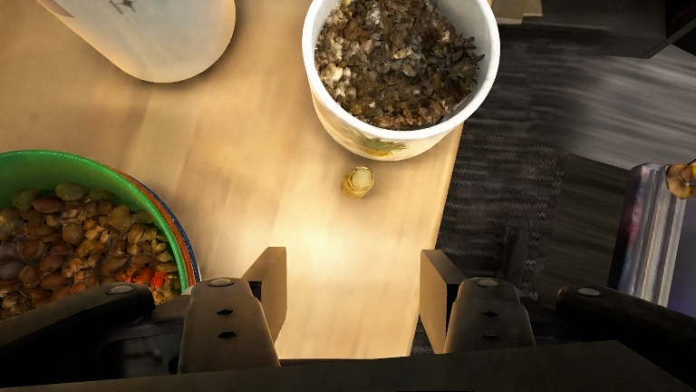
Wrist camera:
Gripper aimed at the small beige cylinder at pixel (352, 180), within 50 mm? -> yes
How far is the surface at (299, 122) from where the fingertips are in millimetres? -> The fingertips are 123 mm from the surface at (299, 122).
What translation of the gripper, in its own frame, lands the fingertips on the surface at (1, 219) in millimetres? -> 144 mm left, 11 mm up and 54 mm forward in the gripper frame.
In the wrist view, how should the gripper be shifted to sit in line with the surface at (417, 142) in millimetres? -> Translate 27 mm right and 42 mm up.
